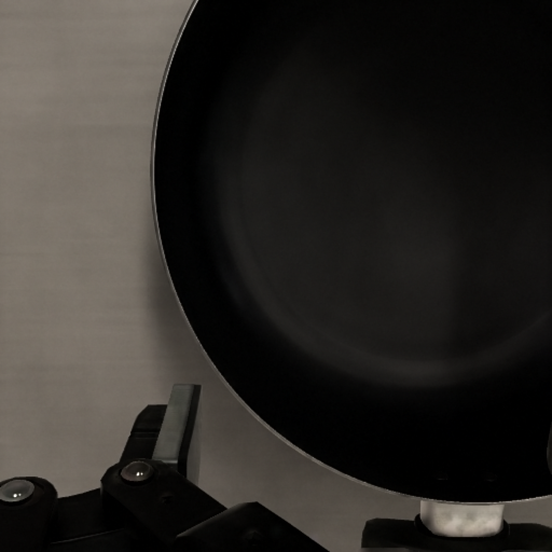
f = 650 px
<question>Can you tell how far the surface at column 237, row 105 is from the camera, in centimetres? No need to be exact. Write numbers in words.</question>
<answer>thirty-two centimetres</answer>
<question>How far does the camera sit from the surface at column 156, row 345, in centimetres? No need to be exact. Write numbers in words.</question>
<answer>thirty-five centimetres</answer>
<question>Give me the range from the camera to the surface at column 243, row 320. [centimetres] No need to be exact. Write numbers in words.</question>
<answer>thirty-two centimetres</answer>
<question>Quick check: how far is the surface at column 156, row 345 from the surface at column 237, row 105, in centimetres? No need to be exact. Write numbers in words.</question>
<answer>thirteen centimetres</answer>
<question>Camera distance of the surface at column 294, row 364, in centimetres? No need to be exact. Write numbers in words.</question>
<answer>thirty-three centimetres</answer>
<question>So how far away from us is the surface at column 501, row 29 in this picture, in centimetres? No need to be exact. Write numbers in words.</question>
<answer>thirty-two centimetres</answer>
